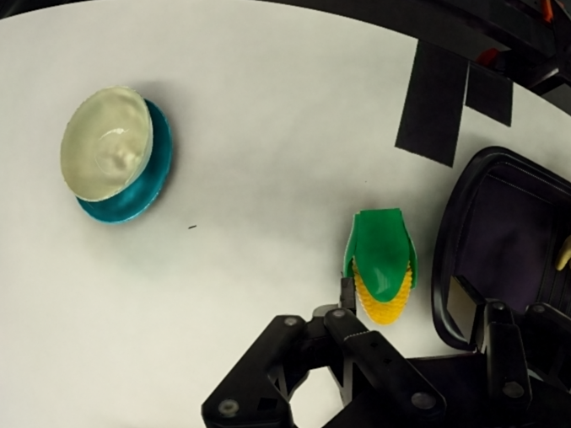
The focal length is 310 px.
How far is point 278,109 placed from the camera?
223mm

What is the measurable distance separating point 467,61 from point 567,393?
0.264 metres

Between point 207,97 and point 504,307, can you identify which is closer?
point 504,307

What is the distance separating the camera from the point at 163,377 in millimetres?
217

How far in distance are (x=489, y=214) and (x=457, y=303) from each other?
11.4 cm

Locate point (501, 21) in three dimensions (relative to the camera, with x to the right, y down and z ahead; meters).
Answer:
(0.191, -0.187, 0.200)

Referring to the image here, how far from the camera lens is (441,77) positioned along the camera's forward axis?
21.8cm

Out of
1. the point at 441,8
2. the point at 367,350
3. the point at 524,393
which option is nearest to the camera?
the point at 524,393

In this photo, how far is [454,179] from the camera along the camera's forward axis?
0.213 m

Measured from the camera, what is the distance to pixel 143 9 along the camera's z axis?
0.773 ft

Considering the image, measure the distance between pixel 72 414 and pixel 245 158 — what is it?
30.8 cm

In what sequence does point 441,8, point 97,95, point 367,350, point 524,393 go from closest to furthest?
point 524,393 < point 367,350 < point 97,95 < point 441,8

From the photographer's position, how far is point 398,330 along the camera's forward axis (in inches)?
8.24

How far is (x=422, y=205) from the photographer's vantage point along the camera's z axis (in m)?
0.214

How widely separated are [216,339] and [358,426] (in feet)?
0.571

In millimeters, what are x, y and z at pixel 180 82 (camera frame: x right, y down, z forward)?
(-87, -106, 228)

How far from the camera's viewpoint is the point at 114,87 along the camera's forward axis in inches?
7.43

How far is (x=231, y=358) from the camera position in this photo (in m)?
0.215

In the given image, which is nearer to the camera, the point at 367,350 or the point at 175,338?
the point at 367,350

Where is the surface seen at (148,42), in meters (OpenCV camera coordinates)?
(-0.127, -0.153, 0.233)

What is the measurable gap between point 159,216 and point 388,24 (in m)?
1.180

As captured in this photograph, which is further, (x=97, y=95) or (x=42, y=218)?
(x=42, y=218)

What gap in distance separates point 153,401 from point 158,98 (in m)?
0.249
